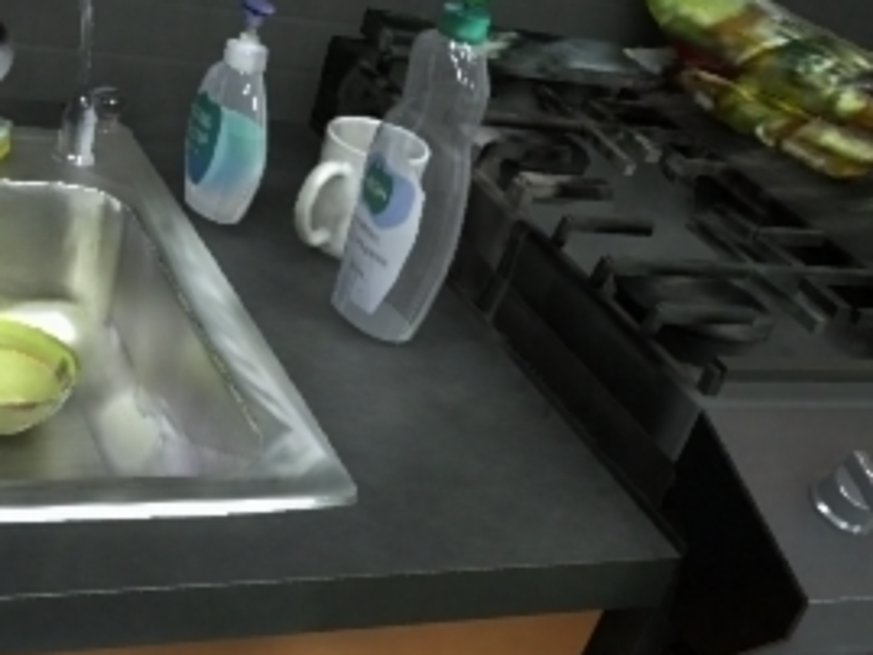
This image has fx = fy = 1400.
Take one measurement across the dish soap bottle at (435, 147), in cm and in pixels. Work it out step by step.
Actual size: about 6.7 cm
Opposite edges: (375, 133), (470, 156)
Size in pixels = sqrt((470 - 375)^2 + (156 - 133)^2) = 98 px
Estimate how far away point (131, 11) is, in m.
1.161
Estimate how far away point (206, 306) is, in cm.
94.4
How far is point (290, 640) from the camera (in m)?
0.799
